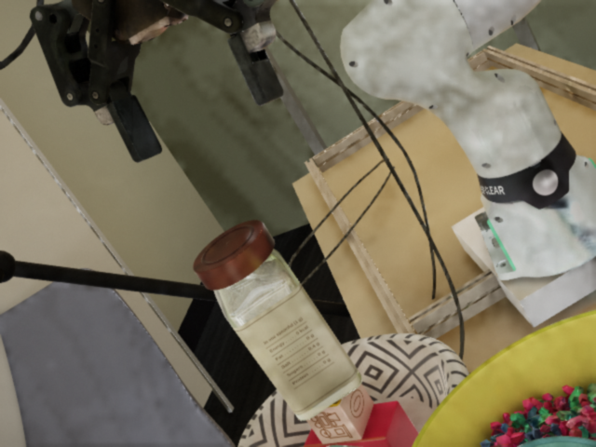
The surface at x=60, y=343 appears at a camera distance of 2.0m.
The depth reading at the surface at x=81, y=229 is 2.3m.
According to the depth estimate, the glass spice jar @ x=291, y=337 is 0.4m from the camera.
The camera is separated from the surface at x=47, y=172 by 2.3m.
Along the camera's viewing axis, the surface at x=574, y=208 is 0.9m out.
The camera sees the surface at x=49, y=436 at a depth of 1.9m.
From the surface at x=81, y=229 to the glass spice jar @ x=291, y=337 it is 2.0m.
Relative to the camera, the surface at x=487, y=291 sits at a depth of 1.1m.
